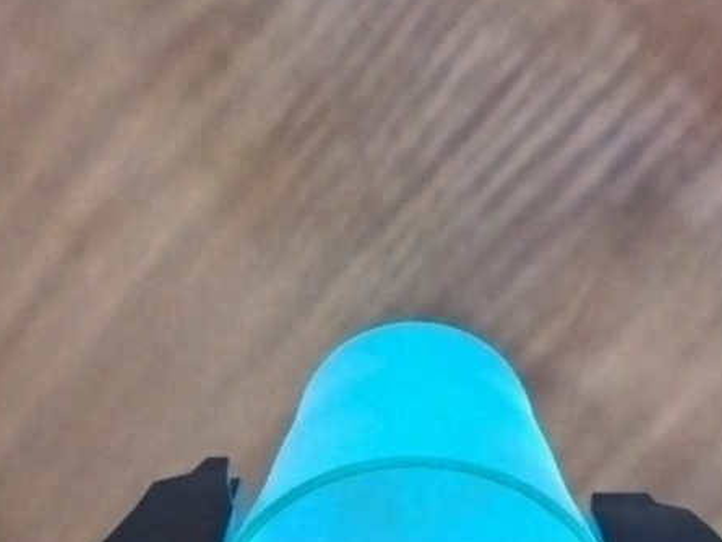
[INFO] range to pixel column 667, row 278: 203 mm
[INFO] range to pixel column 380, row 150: 198 mm
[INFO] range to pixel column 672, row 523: 149 mm
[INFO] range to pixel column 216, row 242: 204 mm
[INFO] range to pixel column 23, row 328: 210 mm
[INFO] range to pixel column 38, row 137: 200 mm
